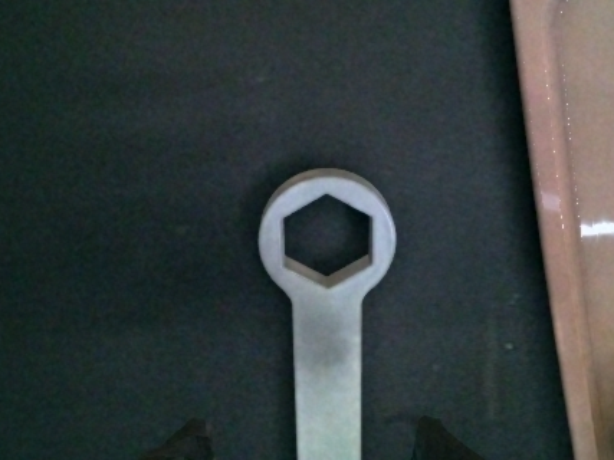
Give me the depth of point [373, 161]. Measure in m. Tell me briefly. The camera sees point [373, 161] at a depth of 0.189 m.
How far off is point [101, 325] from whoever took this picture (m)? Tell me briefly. The camera depth at point [101, 325] is 0.207 m.
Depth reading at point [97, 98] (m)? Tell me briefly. The range from the camera to point [97, 98] is 0.183 m.
